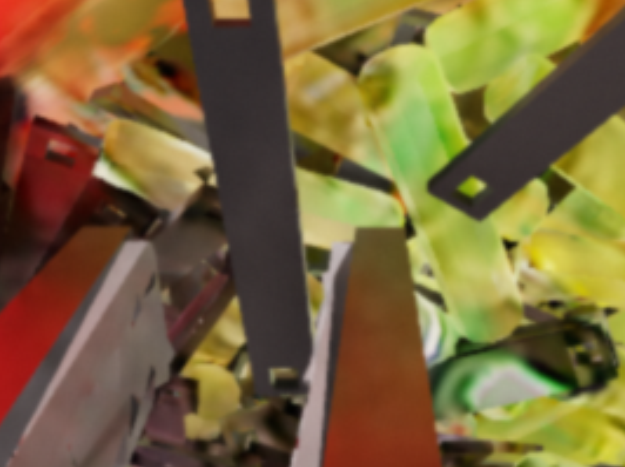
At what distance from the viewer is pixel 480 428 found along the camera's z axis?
5.75 inches

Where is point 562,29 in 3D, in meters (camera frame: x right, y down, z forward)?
(0.026, -0.021, 0.090)

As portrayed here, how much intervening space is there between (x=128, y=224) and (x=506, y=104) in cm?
4.5

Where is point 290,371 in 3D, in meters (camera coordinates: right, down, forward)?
(-0.003, 0.019, 0.123)

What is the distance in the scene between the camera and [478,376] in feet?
0.360

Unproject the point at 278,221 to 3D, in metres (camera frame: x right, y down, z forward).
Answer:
(-0.003, -0.001, 0.089)

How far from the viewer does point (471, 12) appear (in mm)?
94

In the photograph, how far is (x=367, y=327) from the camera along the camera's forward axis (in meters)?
0.064

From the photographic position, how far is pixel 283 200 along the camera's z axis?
0.088 meters

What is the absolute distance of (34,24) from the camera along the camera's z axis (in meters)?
0.079

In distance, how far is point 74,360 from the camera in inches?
2.53

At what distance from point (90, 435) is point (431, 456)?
2.7cm

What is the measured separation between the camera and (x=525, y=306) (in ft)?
0.389

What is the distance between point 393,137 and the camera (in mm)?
94
